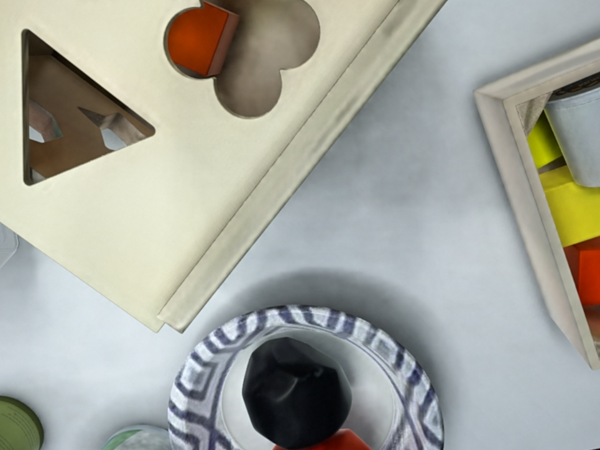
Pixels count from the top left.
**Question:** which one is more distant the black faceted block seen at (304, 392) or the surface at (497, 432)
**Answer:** surface at (497, 432)

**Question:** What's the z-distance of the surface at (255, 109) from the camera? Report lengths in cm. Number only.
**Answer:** 29.3

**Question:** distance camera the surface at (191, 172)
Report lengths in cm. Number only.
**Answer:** 18.4

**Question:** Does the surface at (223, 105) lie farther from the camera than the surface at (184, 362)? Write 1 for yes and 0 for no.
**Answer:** 0

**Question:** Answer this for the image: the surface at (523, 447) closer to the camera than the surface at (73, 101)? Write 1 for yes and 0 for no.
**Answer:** 0

